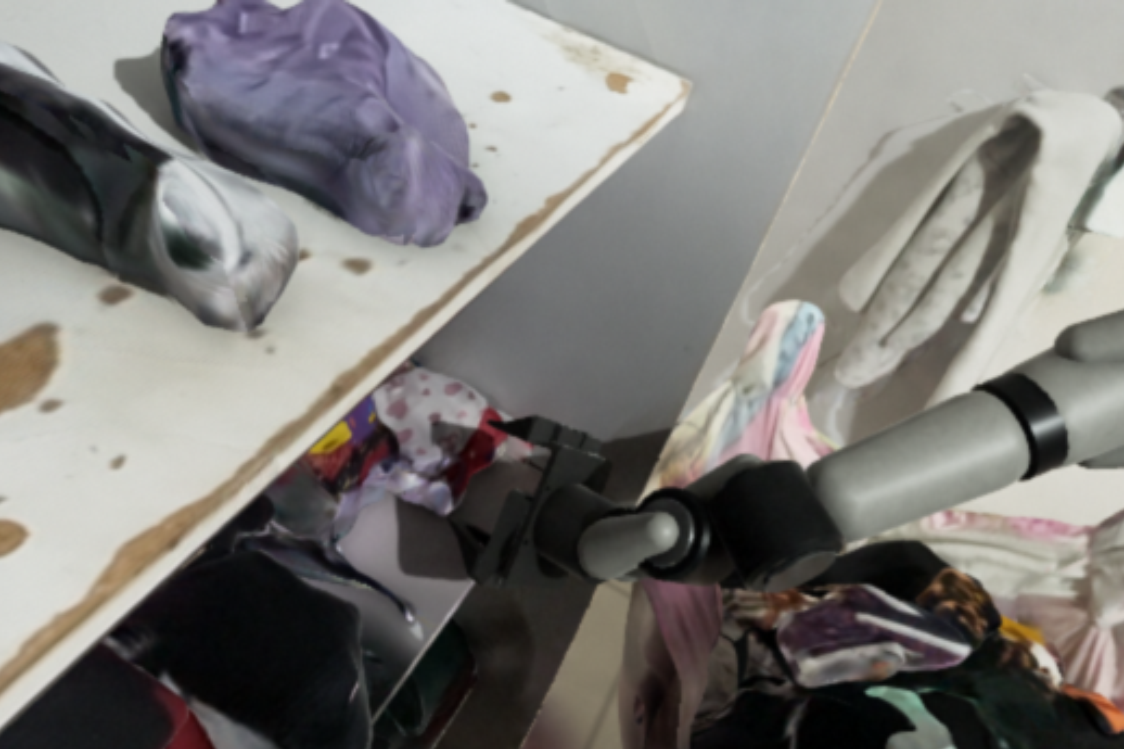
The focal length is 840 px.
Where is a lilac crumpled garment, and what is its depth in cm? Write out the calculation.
Location: (341, 74)
Edge pixels: (165, 29), (470, 170)
Span in the image = √((470 − 165)² + (170 − 29)²) = 336 px
Physical span ≈ 12.8 cm
Distance = focal length × physical span / span in the image = 840 × 12.8 / 336 = 32.0 cm
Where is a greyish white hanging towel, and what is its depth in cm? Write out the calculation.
Location: (999, 259)
Edge pixels: (876, 381), (1068, 93)
Span in the image = √((1068 − 876)² + (381 − 93)²) = 346 px
Physical span ≈ 51.4 cm
Distance = focal length × physical span / span in the image = 840 × 51.4 / 346 = 124.8 cm
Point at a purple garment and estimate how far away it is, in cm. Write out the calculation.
Location: (877, 650)
Edge pixels: (781, 649), (938, 618)
Span in the image = √((938 − 781)² + (649 − 618)²) = 160 px
Physical span ≈ 18.7 cm
Distance = focal length × physical span / span in the image = 840 × 18.7 / 160 = 98.2 cm
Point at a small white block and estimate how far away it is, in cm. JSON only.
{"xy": [1112, 205], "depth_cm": 117.0}
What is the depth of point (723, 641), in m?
1.00
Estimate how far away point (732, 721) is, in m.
0.90
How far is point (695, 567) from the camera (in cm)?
50.2
